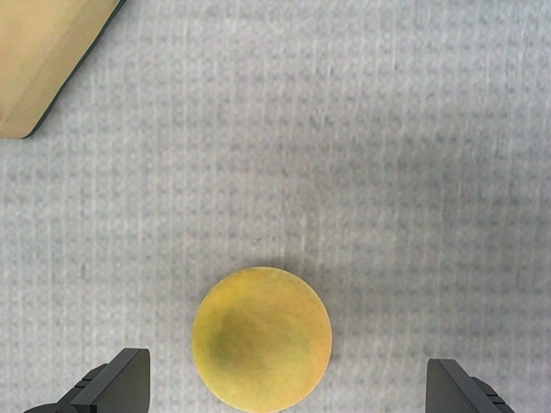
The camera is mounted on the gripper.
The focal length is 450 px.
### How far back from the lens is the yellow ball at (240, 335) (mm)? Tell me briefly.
Depth: 173 millimeters.

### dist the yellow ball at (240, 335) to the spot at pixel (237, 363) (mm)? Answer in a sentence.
The distance is about 11 millimeters.

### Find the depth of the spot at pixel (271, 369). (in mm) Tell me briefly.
Roughly 172 millimeters from the viewpoint.

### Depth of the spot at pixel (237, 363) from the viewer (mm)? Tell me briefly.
172 millimeters, roughly.

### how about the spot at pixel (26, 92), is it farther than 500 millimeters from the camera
No.

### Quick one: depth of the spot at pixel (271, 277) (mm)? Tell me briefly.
Depth: 191 millimeters.

